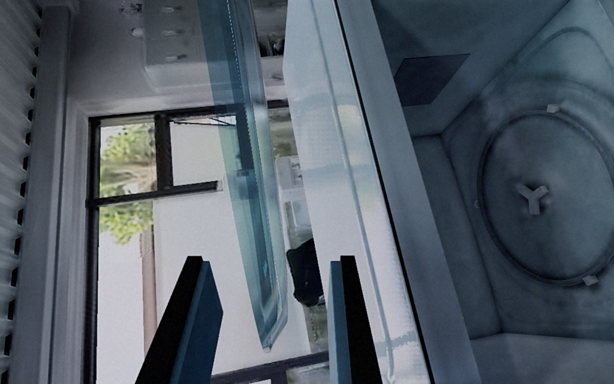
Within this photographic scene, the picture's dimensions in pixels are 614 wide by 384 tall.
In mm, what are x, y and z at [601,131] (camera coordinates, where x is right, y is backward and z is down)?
(249, -306, -52)

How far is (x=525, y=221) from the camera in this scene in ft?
1.325

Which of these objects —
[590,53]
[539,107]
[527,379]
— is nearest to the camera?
[527,379]

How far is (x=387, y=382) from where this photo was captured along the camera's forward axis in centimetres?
24.7

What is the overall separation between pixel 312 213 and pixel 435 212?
0.175m

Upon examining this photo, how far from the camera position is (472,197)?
49.3cm

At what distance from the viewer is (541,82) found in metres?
0.356

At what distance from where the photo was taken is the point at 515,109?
39.7 centimetres

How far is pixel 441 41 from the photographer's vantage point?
0.333 m

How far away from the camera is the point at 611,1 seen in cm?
28.9

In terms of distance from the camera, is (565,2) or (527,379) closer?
(527,379)

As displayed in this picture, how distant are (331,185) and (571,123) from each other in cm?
22.2

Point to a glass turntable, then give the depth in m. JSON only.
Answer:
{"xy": [244, 108], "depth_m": 0.086}

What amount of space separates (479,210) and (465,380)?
1.113ft

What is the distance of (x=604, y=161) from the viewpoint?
0.982ft

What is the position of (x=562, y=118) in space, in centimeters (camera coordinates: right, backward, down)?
(23.5, -33.3, -6.8)

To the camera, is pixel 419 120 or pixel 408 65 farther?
pixel 419 120

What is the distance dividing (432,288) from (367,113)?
0.365 feet
